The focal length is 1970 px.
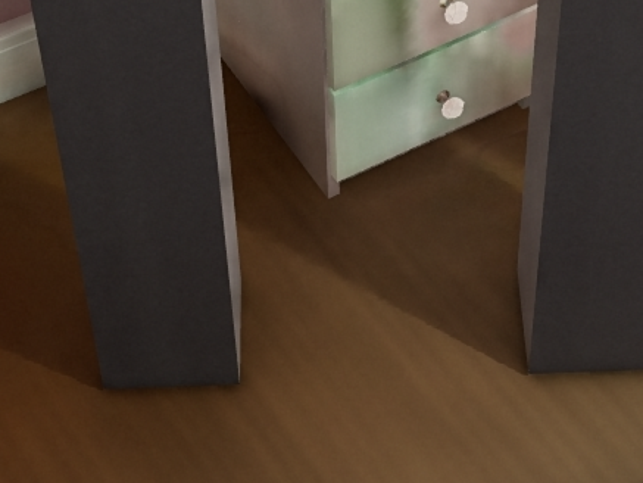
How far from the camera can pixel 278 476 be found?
6.516 feet

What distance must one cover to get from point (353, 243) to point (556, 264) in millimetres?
329

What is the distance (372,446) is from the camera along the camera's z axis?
2005 mm

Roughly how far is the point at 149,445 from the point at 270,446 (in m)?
0.122

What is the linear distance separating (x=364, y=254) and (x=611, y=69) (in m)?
0.530

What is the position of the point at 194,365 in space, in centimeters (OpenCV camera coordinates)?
(-12.9, 12.7, 202.7)

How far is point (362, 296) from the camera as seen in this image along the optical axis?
2.129 metres

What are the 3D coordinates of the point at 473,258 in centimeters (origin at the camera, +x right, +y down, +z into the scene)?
(16.6, 1.9, 216.0)

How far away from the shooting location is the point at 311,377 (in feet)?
6.767

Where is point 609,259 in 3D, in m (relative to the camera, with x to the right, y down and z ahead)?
(0.280, 0.018, 1.908)

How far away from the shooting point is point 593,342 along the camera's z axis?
6.596ft

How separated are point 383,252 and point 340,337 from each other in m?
0.125

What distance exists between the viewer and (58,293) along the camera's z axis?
84.36 inches

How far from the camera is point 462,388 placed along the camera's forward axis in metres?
2.049

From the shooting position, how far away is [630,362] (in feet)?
6.691

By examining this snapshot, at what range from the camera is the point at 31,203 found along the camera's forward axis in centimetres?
222.6
